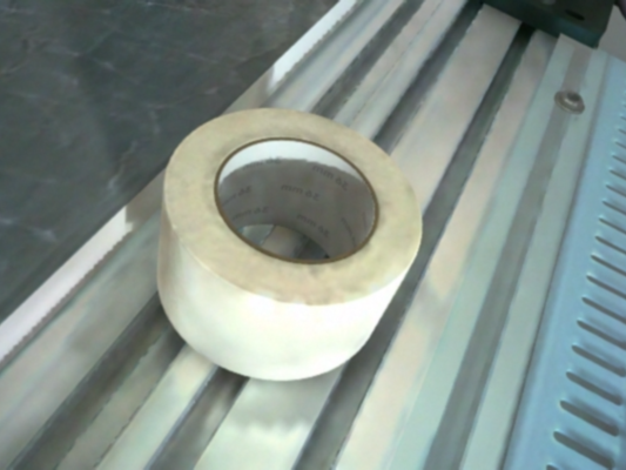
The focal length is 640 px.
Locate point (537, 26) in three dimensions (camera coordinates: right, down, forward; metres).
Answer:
(0.115, -0.107, 0.323)

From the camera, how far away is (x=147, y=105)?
0.220m

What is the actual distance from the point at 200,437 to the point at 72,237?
0.065 metres

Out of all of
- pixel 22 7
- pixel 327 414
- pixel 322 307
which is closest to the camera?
pixel 322 307

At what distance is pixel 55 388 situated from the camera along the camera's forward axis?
0.172 metres

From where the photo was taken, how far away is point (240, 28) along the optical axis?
10.24 inches

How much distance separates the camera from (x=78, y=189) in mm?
191

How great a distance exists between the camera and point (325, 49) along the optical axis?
0.979 feet

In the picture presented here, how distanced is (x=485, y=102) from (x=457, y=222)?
0.297 ft

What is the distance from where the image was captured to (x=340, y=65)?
293mm

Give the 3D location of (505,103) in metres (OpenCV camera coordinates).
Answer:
(0.084, -0.057, 0.275)

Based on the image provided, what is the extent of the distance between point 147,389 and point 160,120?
90 millimetres

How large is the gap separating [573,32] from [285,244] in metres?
0.211

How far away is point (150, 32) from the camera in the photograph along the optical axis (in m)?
0.245

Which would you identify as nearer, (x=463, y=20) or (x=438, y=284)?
(x=438, y=284)

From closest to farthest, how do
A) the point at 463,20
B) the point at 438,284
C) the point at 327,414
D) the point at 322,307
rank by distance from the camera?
the point at 322,307 < the point at 327,414 < the point at 438,284 < the point at 463,20

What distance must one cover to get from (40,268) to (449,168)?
155mm

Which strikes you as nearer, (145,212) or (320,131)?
(320,131)

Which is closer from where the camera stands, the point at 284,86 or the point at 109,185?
the point at 109,185

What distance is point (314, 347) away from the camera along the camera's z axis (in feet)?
0.515

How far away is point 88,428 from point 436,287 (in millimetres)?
108

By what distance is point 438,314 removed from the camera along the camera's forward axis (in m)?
0.196

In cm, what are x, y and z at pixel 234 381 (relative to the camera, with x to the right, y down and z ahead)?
(-2.2, 4.0, 17.7)
